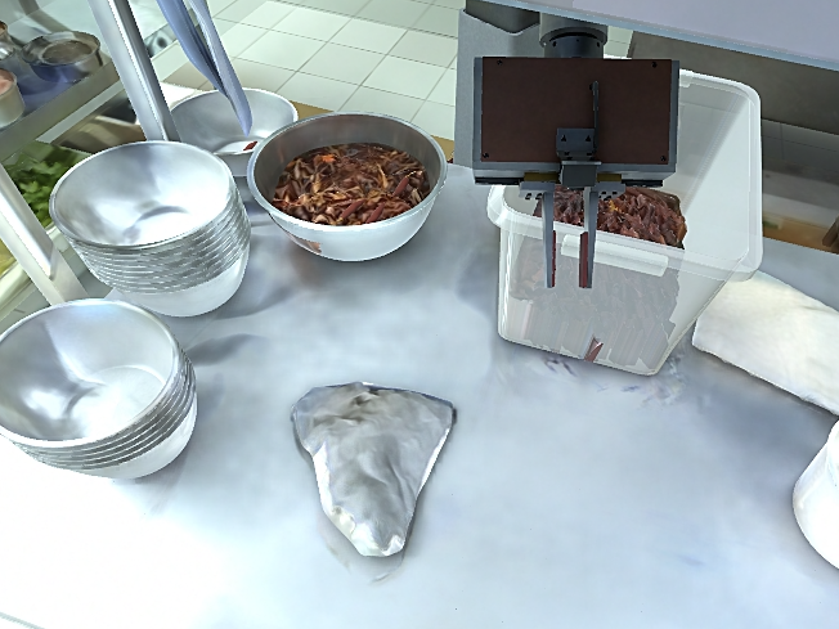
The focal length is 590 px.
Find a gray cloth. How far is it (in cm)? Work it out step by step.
Position in the image: (384, 435)
Endpoints: (298, 435), (423, 484)
Apparent size = sqrt((423 - 298)^2 + (484 - 435)^2) = 134 px
Real size ≈ 13.3 cm
Distance = focal length * real size / apparent size = 590 * 13.3 / 134 = 58.6 cm
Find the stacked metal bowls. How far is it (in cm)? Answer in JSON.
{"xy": [53, 386], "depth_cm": 52.6}
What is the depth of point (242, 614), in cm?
48.3
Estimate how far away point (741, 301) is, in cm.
72.6
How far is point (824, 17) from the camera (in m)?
0.202
